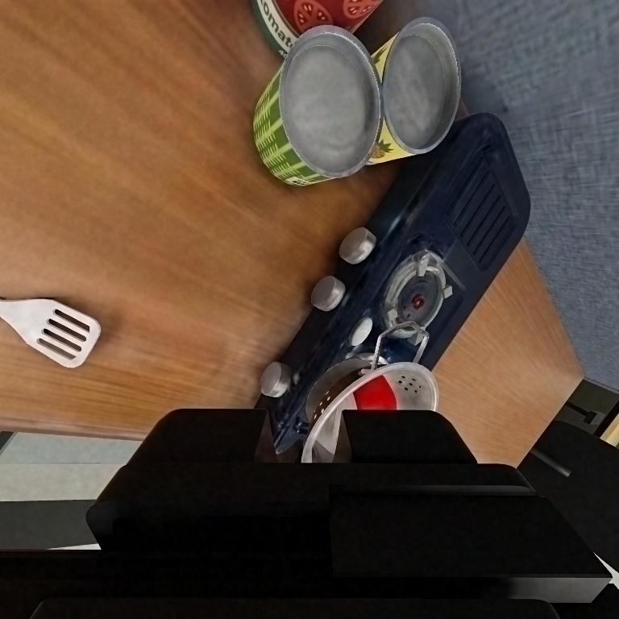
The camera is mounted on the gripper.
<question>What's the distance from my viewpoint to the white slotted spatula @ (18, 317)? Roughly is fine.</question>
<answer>14cm</answer>
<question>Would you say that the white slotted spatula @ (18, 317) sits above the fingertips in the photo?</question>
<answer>yes</answer>
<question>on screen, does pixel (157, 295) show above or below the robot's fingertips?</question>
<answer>above</answer>
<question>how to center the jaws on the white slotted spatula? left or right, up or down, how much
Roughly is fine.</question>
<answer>left 17cm and up 7cm</answer>
